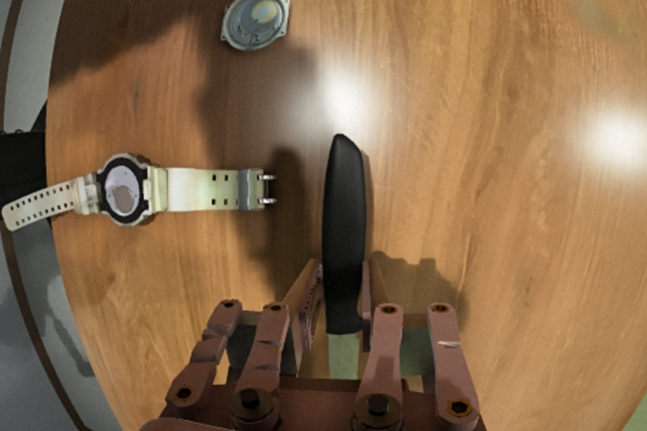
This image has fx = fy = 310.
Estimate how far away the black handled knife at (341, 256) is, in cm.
15.9
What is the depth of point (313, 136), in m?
0.181
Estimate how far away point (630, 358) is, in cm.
23.4
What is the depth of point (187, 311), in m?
0.212
